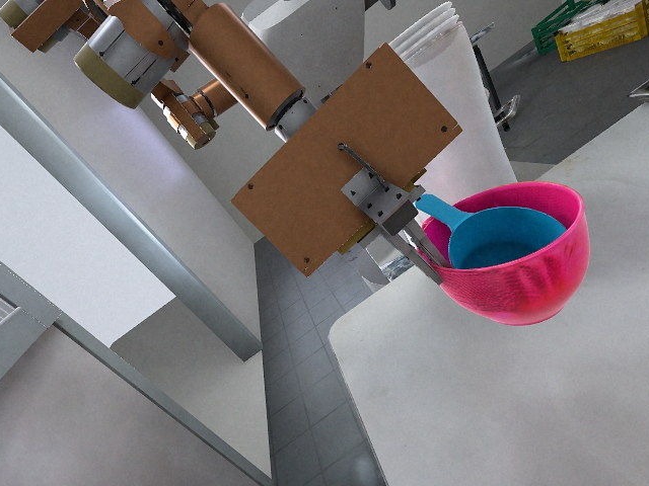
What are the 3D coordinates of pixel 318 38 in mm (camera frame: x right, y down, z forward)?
(-18, -536, 840)

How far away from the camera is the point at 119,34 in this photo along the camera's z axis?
21.1 centimetres

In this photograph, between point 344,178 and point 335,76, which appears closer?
point 344,178

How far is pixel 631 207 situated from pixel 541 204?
1.073 ft

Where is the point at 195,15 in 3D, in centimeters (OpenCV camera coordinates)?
(-9.2, -16.0, 22.0)

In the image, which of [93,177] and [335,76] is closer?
[335,76]

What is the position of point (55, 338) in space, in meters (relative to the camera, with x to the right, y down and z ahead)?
(-0.710, 0.253, 0.796)

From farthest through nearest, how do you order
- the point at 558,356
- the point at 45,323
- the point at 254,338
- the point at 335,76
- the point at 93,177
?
the point at 254,338, the point at 93,177, the point at 335,76, the point at 45,323, the point at 558,356

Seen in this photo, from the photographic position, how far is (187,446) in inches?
38.37

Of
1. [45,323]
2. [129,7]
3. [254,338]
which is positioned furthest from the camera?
[254,338]

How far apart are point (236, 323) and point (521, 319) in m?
1.84

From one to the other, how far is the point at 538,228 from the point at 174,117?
80.7 cm

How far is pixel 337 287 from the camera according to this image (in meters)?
2.10

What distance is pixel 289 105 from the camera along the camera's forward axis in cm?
23.3

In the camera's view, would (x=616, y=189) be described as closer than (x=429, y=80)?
No

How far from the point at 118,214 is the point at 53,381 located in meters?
1.05

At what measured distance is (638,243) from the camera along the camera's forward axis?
1.450ft

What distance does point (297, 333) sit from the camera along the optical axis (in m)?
1.94

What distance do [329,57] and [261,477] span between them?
1.46m

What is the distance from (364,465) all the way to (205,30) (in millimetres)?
1299

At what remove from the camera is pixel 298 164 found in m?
0.23

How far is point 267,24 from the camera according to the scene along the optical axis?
0.77 meters

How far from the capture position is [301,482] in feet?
3.88
